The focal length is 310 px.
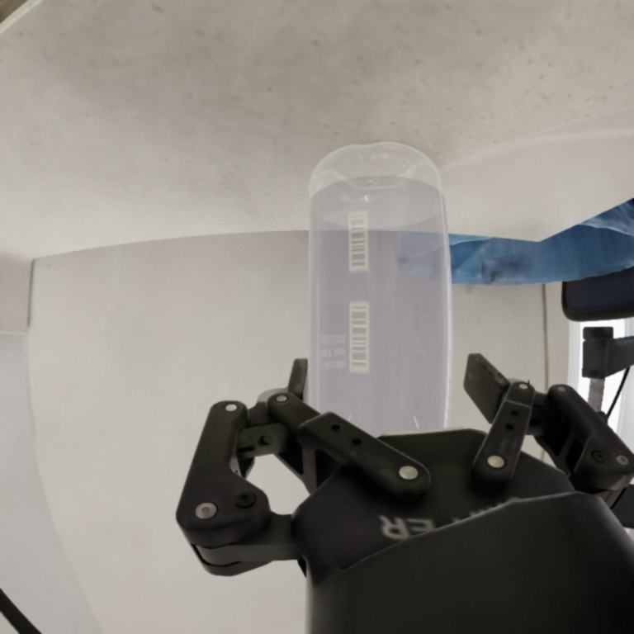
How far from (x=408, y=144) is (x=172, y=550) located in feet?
2.110

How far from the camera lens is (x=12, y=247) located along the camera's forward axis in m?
0.236

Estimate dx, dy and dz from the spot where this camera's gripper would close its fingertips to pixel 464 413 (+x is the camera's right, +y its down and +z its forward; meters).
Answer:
(0.404, 0.264, 0.672)

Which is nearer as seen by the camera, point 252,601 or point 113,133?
point 113,133

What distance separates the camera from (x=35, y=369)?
0.304m

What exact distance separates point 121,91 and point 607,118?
0.663ft

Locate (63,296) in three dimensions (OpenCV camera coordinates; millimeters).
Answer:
(-354, -28, 338)

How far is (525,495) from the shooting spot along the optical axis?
6.1 centimetres

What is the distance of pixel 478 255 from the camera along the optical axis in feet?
2.404

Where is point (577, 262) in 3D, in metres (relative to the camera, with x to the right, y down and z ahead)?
(0.622, -0.129, 0.562)

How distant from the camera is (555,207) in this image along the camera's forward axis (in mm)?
178

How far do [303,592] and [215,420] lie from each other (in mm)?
838

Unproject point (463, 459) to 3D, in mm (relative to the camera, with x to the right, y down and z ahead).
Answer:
(44, 42, 80)

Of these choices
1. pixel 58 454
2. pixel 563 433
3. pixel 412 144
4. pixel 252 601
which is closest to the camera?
pixel 563 433

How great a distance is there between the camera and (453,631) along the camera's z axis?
0.85 inches

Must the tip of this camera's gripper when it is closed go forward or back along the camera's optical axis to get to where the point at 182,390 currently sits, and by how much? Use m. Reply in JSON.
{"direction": "forward", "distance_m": 0.288}

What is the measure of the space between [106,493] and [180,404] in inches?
7.77

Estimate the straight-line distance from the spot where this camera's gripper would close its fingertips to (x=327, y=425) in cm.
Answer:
8.7

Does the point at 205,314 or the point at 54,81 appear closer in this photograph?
the point at 54,81

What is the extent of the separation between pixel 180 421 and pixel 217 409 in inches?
16.27

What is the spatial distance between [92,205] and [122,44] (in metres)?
0.162

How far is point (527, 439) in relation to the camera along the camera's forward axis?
82.2 cm

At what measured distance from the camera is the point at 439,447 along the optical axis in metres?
0.086

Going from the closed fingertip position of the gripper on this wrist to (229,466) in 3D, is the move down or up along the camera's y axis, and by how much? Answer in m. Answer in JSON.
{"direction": "down", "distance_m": 0.017}

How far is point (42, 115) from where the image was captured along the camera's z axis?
78 mm

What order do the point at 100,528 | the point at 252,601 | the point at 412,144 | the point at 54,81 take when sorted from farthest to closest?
the point at 252,601
the point at 100,528
the point at 412,144
the point at 54,81

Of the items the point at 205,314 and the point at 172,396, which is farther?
the point at 205,314
